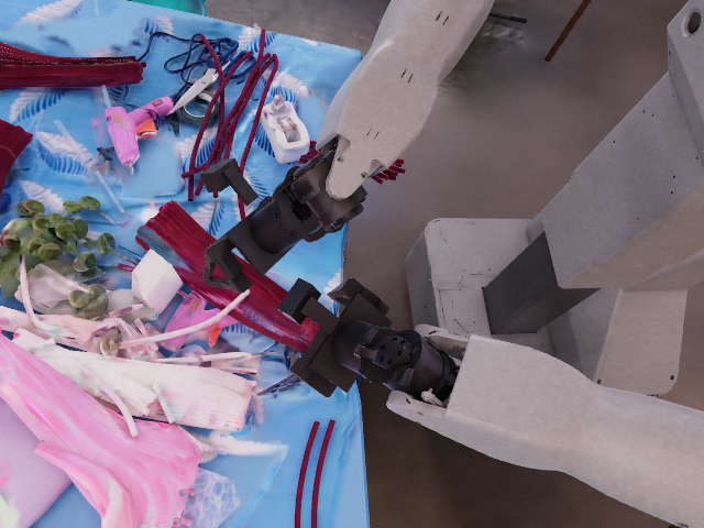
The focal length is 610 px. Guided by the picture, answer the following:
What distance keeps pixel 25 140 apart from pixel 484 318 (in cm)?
102.7

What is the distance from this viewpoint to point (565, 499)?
5.137ft

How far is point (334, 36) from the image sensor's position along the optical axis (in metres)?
2.057

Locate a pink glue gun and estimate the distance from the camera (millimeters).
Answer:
(124, 143), 896 millimeters

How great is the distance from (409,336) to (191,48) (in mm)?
669

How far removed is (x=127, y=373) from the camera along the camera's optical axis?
73.7 cm

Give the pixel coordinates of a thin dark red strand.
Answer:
[314, 492]

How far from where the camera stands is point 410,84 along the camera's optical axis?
2.118 ft

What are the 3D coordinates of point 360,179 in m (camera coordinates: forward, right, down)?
(0.624, 0.008, -0.086)

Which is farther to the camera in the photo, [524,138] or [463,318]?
[524,138]

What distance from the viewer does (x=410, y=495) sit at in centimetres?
149.8

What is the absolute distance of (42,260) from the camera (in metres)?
0.804

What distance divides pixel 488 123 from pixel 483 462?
42.76 inches

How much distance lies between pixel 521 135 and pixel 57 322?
166.0cm

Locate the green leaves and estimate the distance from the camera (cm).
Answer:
(56, 250), 78.9 cm

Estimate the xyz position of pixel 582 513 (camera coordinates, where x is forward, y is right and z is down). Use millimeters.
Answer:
(1560, 589, 636)

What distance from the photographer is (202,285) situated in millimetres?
822

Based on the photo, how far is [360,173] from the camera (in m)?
0.624

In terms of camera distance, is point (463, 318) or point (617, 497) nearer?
point (617, 497)

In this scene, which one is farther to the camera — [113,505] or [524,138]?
[524,138]
